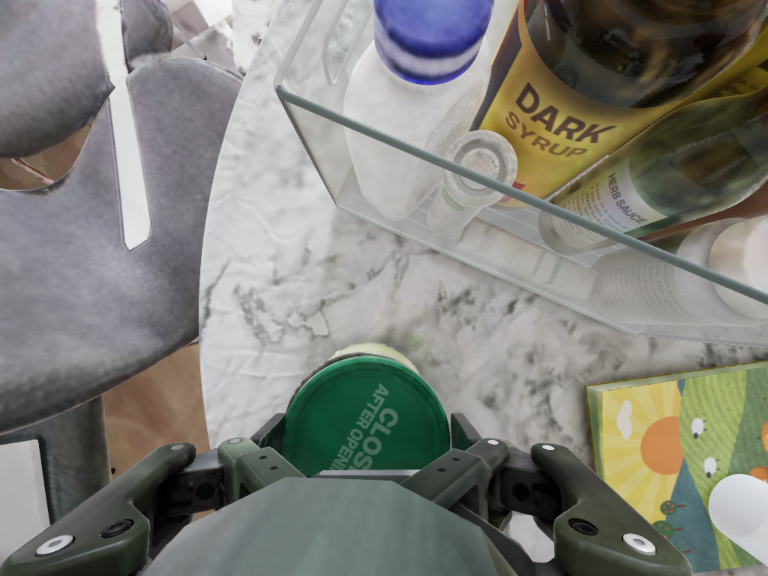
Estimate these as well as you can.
Q1. How far away is the point at (724, 391) from the hand's fingertips? Round it.
A1. 0.24 m

Q2. How far away is the point at (482, 346) from the hand's fingertips? Round it.
A2. 0.10 m

Q3. How far away is the point at (364, 235) from the hand's fingertips? Round it.
A3. 0.13 m

